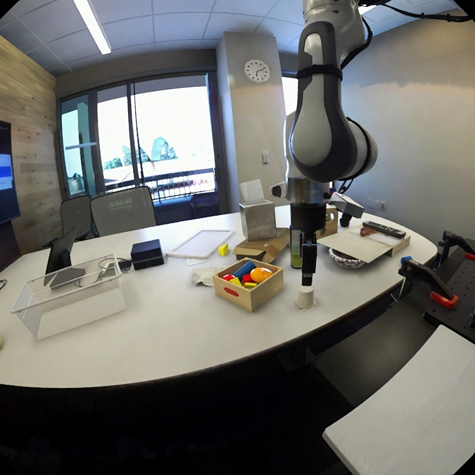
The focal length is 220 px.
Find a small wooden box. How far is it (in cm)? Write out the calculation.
Pixel: (228, 291)
Endpoints: (213, 274), (276, 293)
Size in the image = sqrt((276 - 213)^2 + (293 - 274)^2) = 66 px
Actual size: about 17.1 cm
Depth = focal length * actual size / size in the image = 220 * 17.1 / 66 = 57.0 cm
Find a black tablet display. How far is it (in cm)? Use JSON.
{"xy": [62, 247], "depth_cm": 67.1}
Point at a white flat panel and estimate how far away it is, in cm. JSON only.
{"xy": [198, 242], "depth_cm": 99.1}
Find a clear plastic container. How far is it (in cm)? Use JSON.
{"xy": [62, 296], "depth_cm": 40.0}
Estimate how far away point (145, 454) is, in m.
0.595
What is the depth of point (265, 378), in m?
1.038
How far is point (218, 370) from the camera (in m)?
0.364
